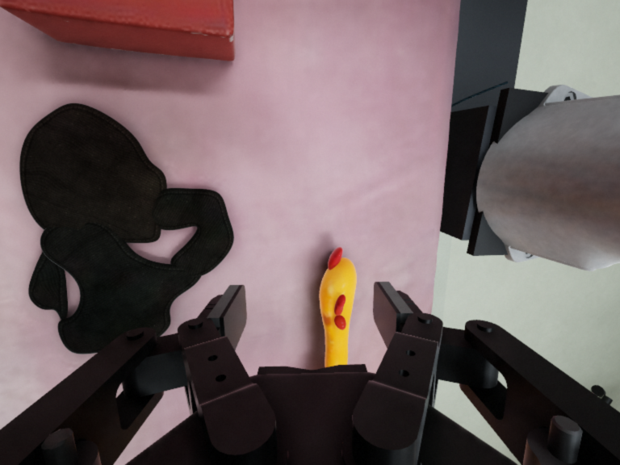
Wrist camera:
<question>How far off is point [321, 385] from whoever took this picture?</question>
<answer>7.5 centimetres, roughly.</answer>
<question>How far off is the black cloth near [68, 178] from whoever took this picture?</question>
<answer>21.2 centimetres, roughly.</answer>
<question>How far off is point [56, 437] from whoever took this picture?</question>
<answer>6.0 centimetres, roughly.</answer>
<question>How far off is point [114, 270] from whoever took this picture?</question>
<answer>23.3 centimetres, roughly.</answer>
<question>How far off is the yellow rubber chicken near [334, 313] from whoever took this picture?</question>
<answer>25.3 centimetres, roughly.</answer>
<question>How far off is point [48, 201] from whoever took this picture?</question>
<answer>21.3 centimetres, roughly.</answer>
